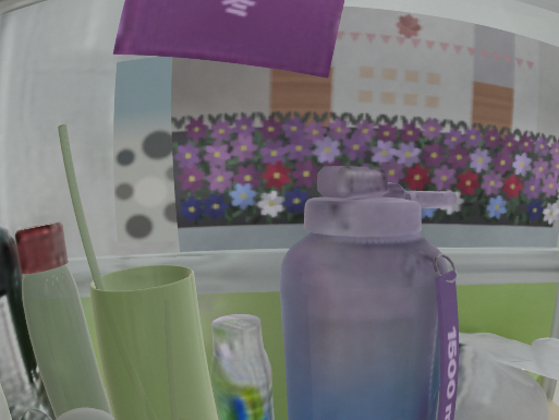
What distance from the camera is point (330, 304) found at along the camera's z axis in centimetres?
21.9

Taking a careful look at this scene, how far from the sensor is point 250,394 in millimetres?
256

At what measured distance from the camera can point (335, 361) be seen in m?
0.22

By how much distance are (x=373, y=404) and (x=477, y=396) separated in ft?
0.23

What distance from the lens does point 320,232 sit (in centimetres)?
23.9

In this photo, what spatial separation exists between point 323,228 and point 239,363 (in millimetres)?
106

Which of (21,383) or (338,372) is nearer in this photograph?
(338,372)

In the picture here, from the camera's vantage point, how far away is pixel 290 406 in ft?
0.85

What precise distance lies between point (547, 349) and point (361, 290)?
179mm

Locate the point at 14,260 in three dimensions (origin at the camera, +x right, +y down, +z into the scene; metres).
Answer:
(-0.224, 0.029, 0.294)

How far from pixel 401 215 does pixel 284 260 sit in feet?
0.26

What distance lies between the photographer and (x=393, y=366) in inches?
8.45

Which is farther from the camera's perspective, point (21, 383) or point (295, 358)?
point (21, 383)

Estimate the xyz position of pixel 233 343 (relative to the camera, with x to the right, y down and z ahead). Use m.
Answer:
(-0.032, 0.085, 0.256)

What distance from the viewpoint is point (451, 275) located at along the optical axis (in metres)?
0.21

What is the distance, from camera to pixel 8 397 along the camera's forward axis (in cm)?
26.8

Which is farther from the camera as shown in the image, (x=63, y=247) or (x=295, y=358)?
(x=63, y=247)
